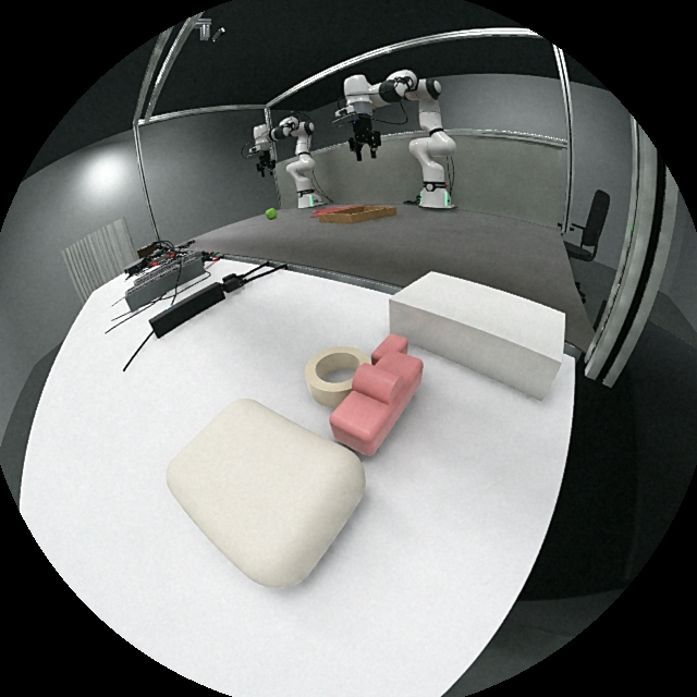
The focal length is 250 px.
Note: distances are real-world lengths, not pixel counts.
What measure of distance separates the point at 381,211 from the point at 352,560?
1124 millimetres

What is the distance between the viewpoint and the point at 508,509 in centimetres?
12.5

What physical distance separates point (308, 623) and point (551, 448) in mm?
218

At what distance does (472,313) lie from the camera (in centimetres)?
23.0

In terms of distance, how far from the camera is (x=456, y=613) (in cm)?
7.7

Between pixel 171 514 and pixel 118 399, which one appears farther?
pixel 118 399

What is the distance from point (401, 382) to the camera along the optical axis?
18.8 cm

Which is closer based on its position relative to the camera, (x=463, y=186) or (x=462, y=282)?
(x=462, y=282)

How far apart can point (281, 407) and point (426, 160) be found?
4.356 ft

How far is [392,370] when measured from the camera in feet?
0.680

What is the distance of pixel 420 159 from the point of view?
3.265 feet

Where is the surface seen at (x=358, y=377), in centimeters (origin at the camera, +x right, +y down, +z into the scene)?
(0.8, 2.2, 18.8)

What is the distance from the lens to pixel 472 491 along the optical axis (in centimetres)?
14.3

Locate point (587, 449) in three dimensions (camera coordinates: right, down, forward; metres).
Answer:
(0.449, 0.189, 0.296)

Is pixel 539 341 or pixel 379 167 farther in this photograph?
pixel 379 167

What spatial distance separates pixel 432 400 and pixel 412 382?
3.3 cm

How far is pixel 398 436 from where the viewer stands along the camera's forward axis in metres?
0.190
